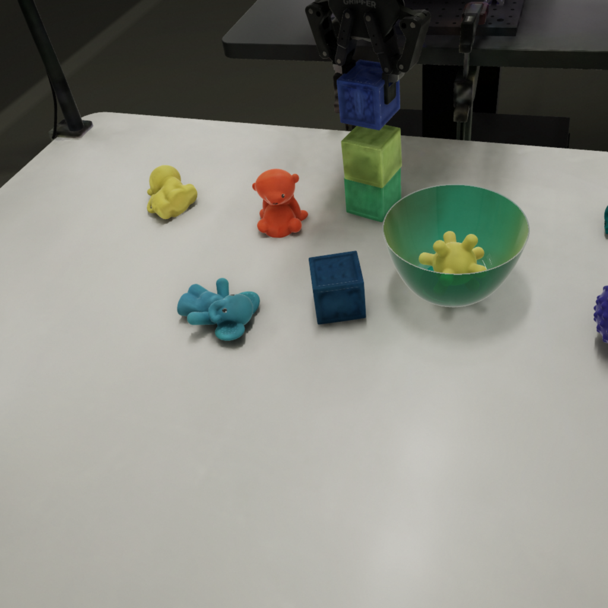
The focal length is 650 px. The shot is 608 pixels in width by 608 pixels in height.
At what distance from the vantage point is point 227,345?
713mm

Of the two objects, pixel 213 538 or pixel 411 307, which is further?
pixel 411 307

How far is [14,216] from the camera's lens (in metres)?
0.94

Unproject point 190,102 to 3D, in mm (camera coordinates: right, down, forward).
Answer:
(-432, -770, 2473)

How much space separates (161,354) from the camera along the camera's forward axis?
2.347ft

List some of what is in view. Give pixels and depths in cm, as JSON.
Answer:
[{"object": "red orange toy animal", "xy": [281, 224], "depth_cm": 83.0}, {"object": "light green block", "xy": [376, 154], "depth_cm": 76.4}, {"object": "yellow toy", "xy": [161, 185], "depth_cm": 90.6}, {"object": "dark blue block", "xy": [331, 287], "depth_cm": 68.1}]

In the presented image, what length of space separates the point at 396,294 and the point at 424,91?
485 mm

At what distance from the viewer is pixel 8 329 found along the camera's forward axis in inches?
30.47

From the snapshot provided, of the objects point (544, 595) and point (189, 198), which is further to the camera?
point (189, 198)

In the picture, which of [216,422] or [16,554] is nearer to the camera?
[16,554]

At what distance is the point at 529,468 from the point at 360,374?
7.26 inches

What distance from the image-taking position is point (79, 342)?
74.4 centimetres

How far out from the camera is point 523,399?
618mm

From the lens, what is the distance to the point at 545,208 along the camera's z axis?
32.10 inches

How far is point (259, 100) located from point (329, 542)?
211.5 cm

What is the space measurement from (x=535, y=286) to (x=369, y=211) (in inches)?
9.07

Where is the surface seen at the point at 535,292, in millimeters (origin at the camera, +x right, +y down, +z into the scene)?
(255, -13, 715)

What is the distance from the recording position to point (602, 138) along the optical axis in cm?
197.9
